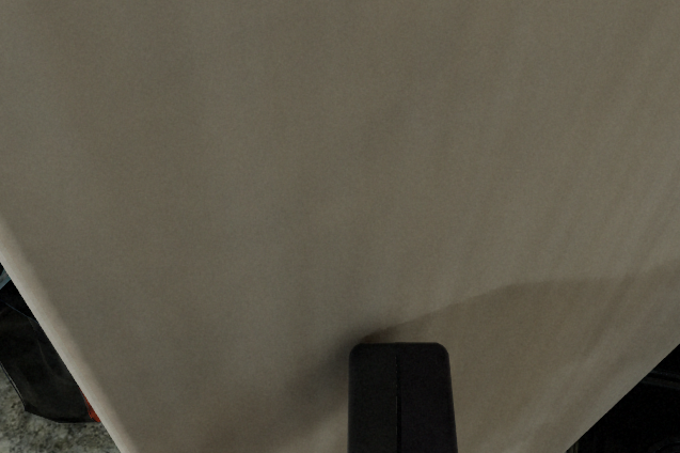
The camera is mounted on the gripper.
<question>How much lateral travel brings the tool tip in line with pixel (604, 338)?</question>
<answer>71mm right</answer>
<question>What's the remaining forward stroke to pixel (677, 130)?</question>
<answer>50mm</answer>
<question>Pixel (571, 387) sideways from the fingers: how far?</question>
<answer>67mm right</answer>
